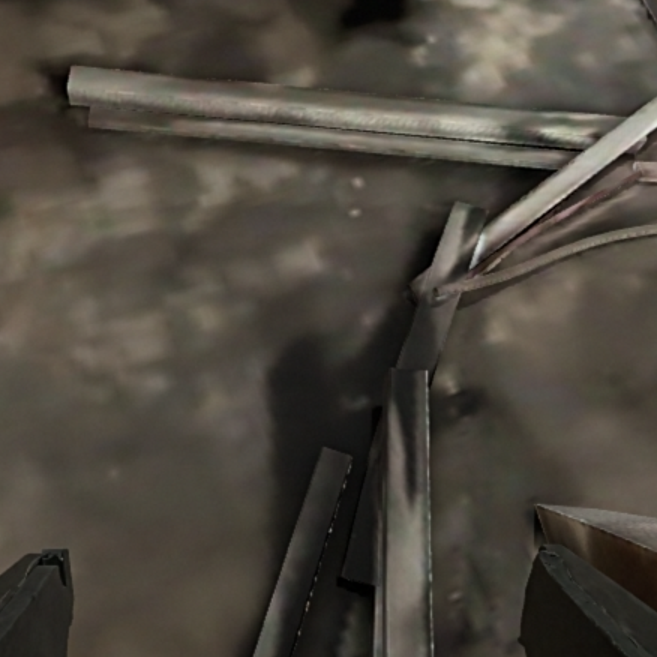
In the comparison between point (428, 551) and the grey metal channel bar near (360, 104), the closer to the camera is point (428, 551).
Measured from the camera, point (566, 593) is 8 cm away.
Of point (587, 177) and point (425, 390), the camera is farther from point (587, 177).
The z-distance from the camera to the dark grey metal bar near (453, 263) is 40 cm.
